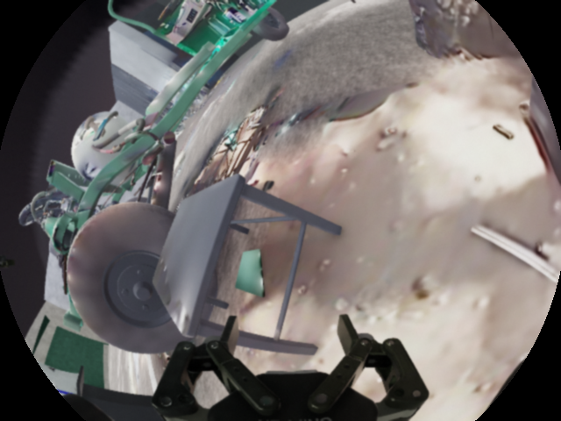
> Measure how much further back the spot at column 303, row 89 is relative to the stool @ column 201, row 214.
16.9 in more distance.
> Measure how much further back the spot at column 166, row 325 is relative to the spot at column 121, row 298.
2.4 in more distance.
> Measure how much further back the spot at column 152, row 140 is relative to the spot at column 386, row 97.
6.8 in more distance.
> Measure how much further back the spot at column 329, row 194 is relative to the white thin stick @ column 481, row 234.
8.9 in more distance.
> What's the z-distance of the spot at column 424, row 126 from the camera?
It's roughly 10.9 in from the lens.
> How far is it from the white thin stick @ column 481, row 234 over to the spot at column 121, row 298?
~27.6 in
